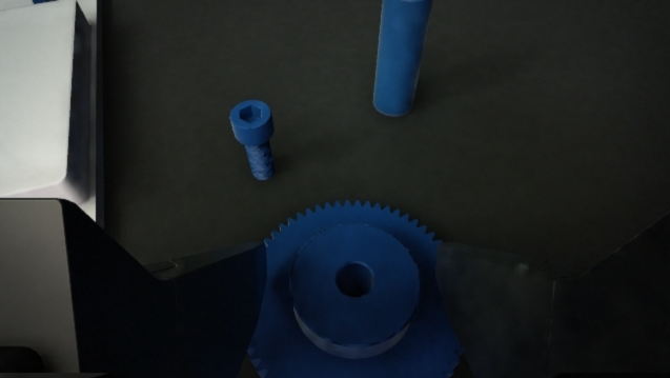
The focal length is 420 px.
| the blue cylinder near column 391, row 90 z distance from camera | 6.2 in |
| spatial distance the spot at column 340, row 347 to the blue cylinder near column 391, row 90 | 3.8 in |
| depth to the spot at column 457, row 117 | 6.6 in |
